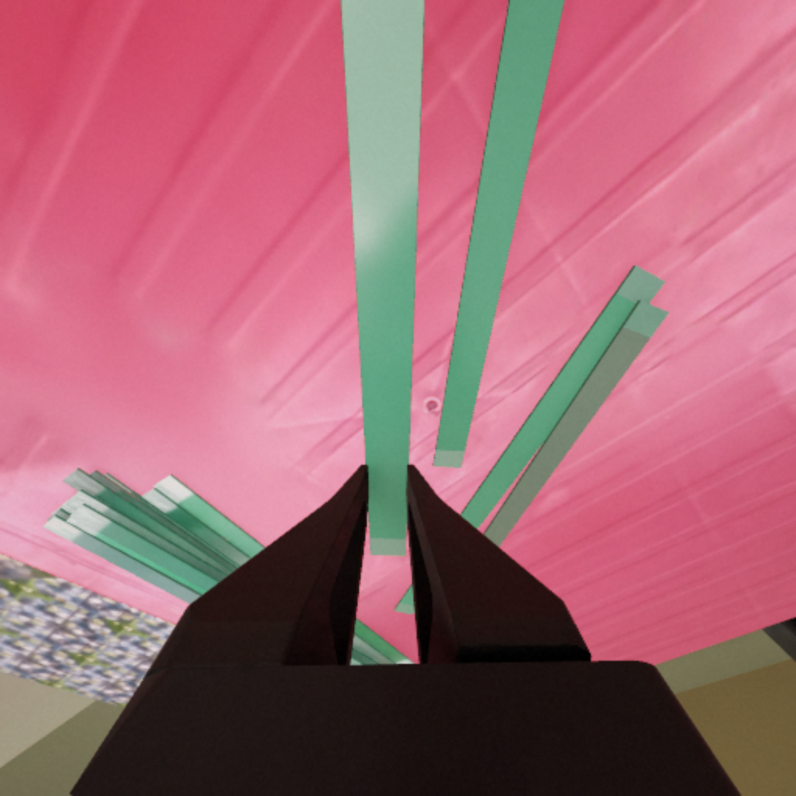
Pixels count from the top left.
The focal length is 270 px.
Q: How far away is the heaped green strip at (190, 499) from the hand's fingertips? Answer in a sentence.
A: From the end effector fingertips to the heaped green strip at (190, 499) it is 151 millimeters.
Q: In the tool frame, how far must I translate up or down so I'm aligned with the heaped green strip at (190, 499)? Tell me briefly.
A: Move 57 millimeters down.
